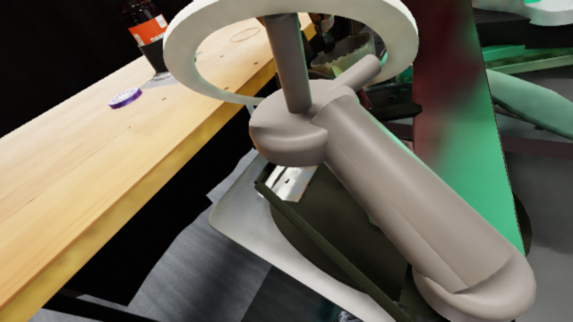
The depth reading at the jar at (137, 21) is 419 mm.
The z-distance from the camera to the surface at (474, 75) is 93 mm.
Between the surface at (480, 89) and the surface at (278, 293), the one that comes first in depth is the surface at (480, 89).
